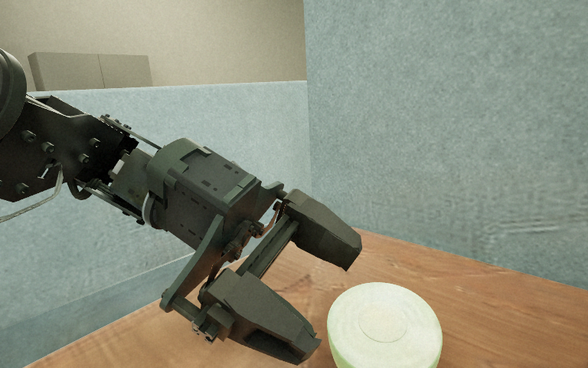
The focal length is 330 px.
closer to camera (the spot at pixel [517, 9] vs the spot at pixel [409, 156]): The spot at pixel [517, 9].
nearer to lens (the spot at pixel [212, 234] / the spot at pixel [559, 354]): The spot at pixel [212, 234].
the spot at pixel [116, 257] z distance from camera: 29.0 cm.
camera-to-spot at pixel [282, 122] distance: 46.7 cm.
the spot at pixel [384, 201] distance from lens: 32.0 cm.
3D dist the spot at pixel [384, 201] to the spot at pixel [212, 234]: 21.5 cm.
